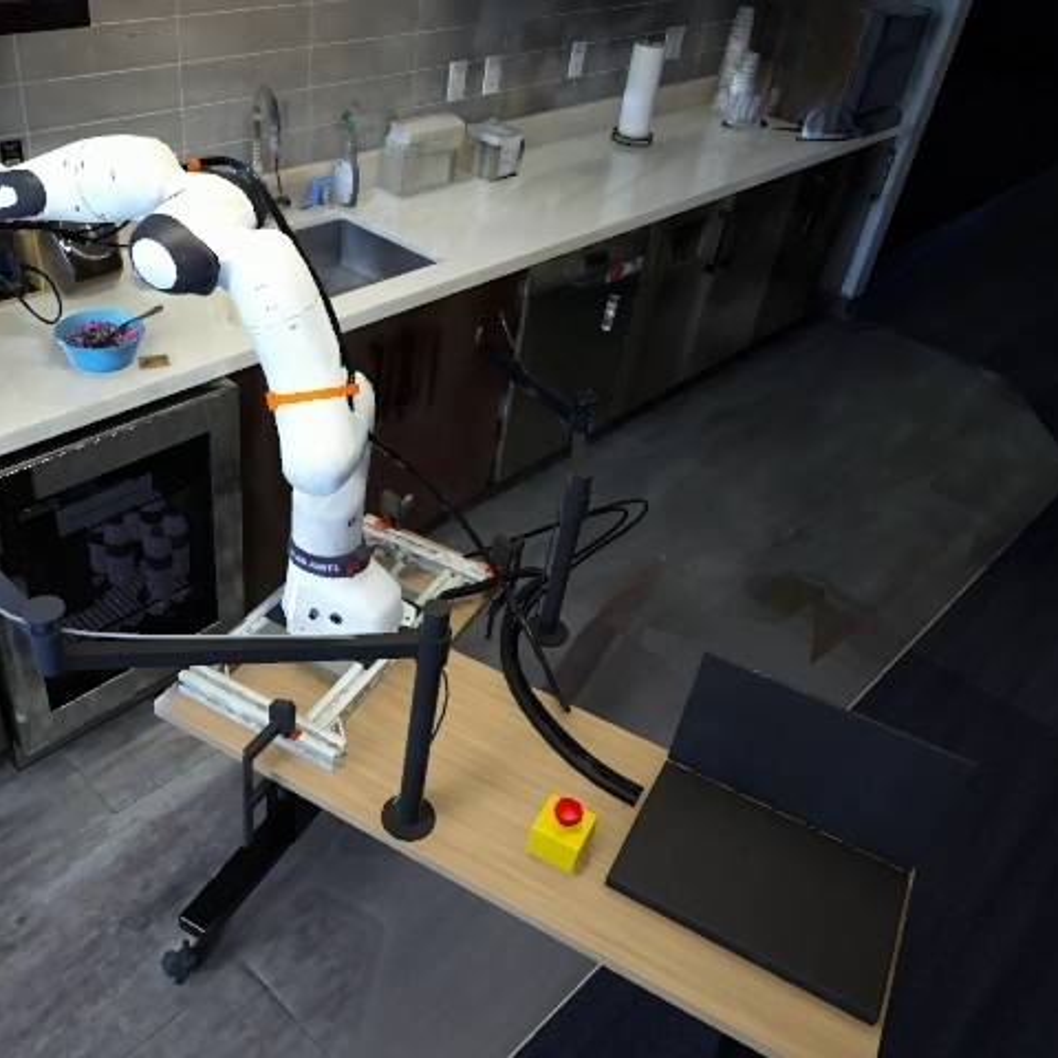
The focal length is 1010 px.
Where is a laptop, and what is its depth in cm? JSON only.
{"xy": [801, 935], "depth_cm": 128.1}
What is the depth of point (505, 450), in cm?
315.3
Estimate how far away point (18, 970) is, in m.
1.939
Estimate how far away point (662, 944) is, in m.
1.278
